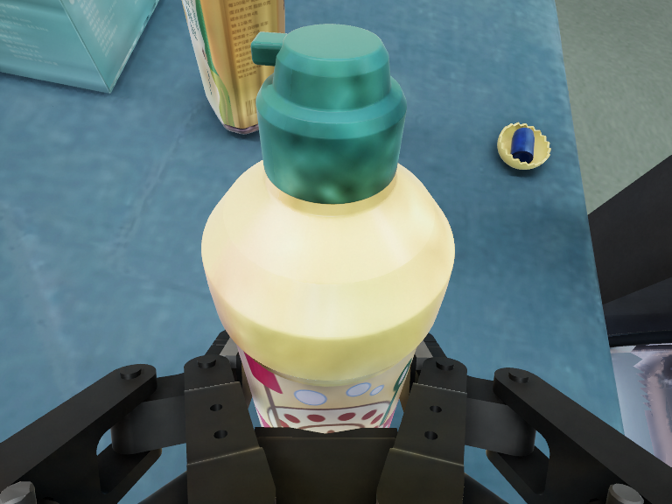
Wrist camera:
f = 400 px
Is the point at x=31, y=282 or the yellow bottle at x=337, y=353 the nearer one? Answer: the yellow bottle at x=337, y=353
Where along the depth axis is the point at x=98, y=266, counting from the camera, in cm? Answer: About 29cm.
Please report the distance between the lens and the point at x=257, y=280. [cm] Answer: Roughly 8cm from the viewpoint.
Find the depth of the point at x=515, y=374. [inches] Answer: About 4in from the camera.
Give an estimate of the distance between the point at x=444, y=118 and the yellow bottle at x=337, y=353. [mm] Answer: Best guess: 352mm.
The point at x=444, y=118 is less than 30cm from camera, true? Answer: No.
